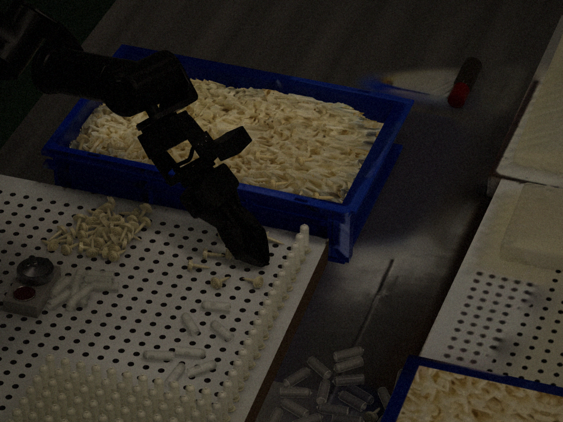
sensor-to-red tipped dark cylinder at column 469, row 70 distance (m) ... 3.60
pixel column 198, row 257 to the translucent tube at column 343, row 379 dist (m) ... 0.34
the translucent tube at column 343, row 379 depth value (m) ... 2.96
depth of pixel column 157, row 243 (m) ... 3.16
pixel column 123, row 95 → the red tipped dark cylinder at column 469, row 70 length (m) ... 0.85
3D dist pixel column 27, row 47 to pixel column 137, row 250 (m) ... 0.38
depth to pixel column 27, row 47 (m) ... 3.15
